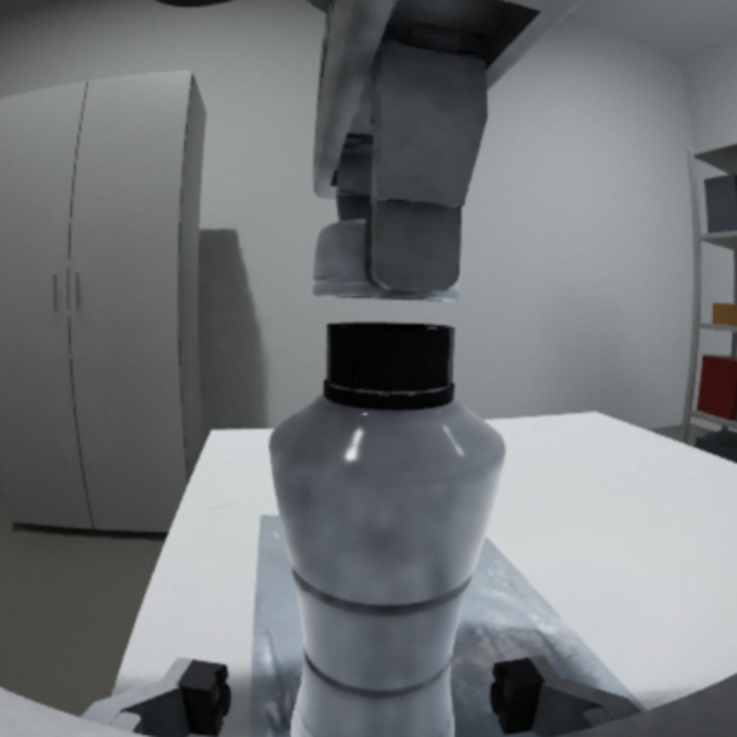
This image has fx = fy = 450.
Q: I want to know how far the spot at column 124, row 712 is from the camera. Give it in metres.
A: 0.072 m
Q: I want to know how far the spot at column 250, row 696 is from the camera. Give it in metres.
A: 0.176 m
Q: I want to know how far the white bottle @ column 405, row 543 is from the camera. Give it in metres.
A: 0.097 m
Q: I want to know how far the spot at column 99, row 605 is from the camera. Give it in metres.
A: 1.161 m
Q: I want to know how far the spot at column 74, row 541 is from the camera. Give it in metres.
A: 1.517 m
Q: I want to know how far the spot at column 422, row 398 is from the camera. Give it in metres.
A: 0.107 m
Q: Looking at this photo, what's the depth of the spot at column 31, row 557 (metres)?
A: 1.332 m
